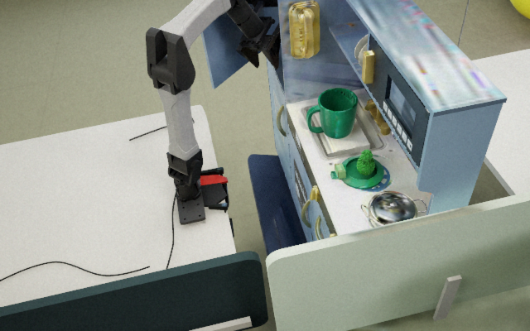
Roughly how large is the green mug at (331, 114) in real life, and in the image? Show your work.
Actual size ≈ 12.5 cm
Endpoints: (325, 135), (339, 87)
Apparent size = √((339 − 325)² + (135 − 87)²) = 50 px
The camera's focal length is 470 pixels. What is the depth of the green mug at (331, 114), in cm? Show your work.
Distance = focal length × actual size ÷ apparent size = 470 × 12.5 ÷ 50 = 117.5 cm
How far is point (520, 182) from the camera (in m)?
1.413
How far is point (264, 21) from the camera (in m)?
1.240
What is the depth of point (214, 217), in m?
1.254
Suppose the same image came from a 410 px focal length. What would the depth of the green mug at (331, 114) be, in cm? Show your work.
Distance = focal length × actual size ÷ apparent size = 410 × 12.5 ÷ 50 = 102.5 cm
